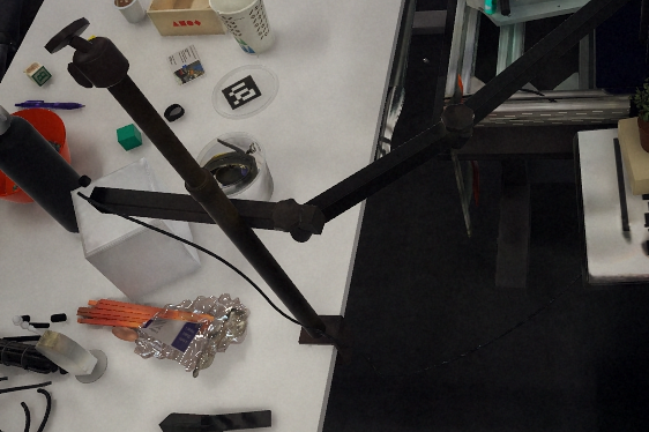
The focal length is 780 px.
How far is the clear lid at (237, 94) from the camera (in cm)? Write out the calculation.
Physical size ~ 11.8 cm
Endpoints: (213, 107), (276, 76)
Size in pixels = sqrt((276 - 213)**2 + (107 - 76)**2) = 70 px
Distance = focal length * physical size / size in pixels = 780 * 11.8 / 70 = 131.5 cm
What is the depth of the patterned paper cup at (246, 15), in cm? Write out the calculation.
Physical size ~ 7.3 cm
Endpoints: (222, 22), (265, 10)
Size in pixels = sqrt((265 - 222)**2 + (22 - 10)**2) = 45 px
Distance = focal length * physical size / size in pixels = 780 * 7.3 / 45 = 126.5 cm
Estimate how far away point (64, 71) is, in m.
1.445
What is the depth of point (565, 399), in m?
1.674
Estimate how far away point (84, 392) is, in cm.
106.2
